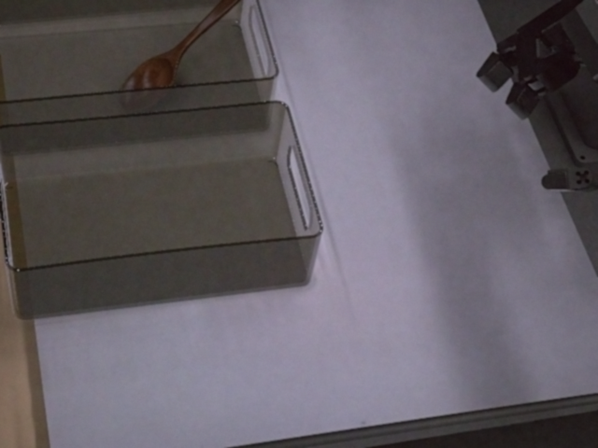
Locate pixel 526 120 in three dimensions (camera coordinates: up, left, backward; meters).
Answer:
(0.102, -0.226, -1.263)

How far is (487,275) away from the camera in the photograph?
1.14 meters

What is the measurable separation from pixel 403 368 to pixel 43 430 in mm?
300

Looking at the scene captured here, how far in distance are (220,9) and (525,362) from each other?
1.439ft

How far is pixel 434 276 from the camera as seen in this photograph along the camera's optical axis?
1133mm

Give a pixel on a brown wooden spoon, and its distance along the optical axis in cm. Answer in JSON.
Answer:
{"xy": [146, 77], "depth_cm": 122.1}

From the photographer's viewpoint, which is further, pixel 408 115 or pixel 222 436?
pixel 408 115

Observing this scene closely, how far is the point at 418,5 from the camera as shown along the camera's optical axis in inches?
52.92

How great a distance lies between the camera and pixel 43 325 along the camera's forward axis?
41.74 inches

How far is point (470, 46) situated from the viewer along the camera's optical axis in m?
1.32

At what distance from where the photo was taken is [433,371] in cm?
107.3

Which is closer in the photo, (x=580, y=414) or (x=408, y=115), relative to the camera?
(x=408, y=115)

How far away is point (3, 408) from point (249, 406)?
19.9 cm

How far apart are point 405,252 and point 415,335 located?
88mm

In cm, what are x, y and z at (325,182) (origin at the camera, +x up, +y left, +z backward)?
(3.9, -2.5, -118.5)

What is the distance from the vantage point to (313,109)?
1.24m

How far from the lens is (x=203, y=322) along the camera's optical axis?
42.43 inches

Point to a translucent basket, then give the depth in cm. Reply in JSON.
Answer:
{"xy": [134, 212], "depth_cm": 113.6}

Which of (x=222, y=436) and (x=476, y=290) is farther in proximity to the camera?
(x=476, y=290)
